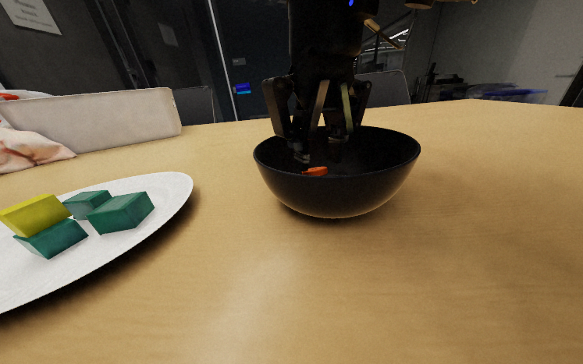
(1) Tell me the distance from the viewpoint to the white plastic bin located at (59, 120). (Unit: inches) Digits only.
Solution: 19.9
(2) Can you tell me whether the yellow block located at (31, 220) or the pale pink crumpled cloth located at (8, 160) is closer to the camera?
Solution: yellow block
(3) Pixel (184, 288) to the green block located at (134, 204), how far? (Unit: inches) Digits only.
Solution: 5.1
